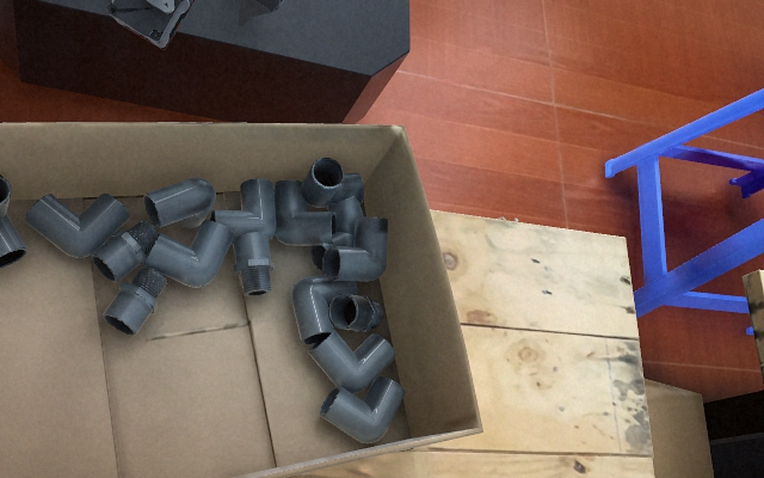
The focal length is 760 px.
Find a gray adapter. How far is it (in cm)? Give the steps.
Position in the image: (339, 316)
Edge pixels: (355, 295), (355, 331)
Span in the image = 331 - 295 = 36 px
Actual span: about 2.6 cm
Depth = focal length * actual span / span in the image = 760 * 2.6 / 36 = 54.9 cm
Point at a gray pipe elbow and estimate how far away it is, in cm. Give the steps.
Position in the image: (216, 237)
Edge pixels: (160, 233), (221, 264)
Span in the image = sqrt((221 - 160)^2 + (264 - 233)^2) = 68 px
Actual span: about 4.7 cm
Depth = focal length * actual span / span in the image = 760 * 4.7 / 68 = 52.5 cm
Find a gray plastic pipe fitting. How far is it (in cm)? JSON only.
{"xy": [55, 227], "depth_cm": 50.5}
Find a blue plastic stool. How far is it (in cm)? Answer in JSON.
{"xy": [676, 281], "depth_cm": 130.9}
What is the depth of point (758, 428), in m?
1.14
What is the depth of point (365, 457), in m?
0.45
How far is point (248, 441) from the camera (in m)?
0.53
